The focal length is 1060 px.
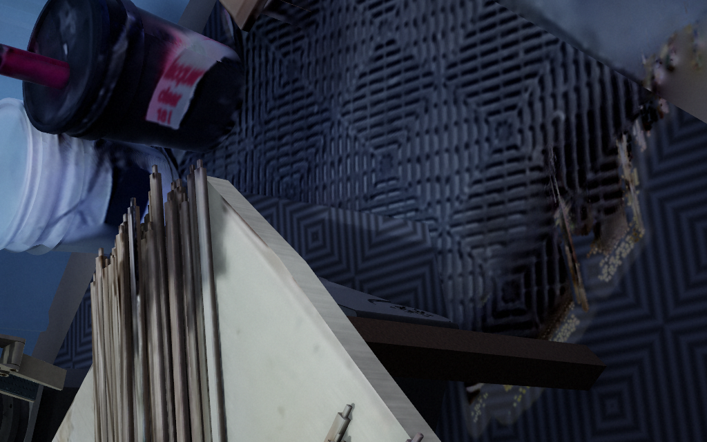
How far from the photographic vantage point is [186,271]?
113.4cm

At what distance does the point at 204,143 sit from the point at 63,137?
12.17 inches

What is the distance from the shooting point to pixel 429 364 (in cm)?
136.8

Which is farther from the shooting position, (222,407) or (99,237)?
(99,237)

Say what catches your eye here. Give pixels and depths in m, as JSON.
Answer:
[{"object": "black bucket", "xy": [146, 98], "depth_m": 2.224}, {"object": "wooden stick", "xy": [210, 293], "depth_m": 1.107}]

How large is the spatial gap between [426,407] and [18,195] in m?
1.077

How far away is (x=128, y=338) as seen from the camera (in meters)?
1.164

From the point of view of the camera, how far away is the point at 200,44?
7.695 feet

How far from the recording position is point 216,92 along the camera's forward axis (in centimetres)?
234.5

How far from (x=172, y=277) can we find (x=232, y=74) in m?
1.306

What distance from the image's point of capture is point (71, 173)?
2339 mm

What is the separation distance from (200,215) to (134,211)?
0.306ft

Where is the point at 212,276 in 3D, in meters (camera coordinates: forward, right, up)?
(1.116, -0.149, -0.059)

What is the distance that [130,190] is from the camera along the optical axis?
245.8 cm

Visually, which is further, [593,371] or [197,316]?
[593,371]

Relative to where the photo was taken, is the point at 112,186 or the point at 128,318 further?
the point at 112,186

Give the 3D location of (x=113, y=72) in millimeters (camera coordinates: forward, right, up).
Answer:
(2149, -488, 301)

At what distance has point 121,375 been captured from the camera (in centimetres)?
115.3
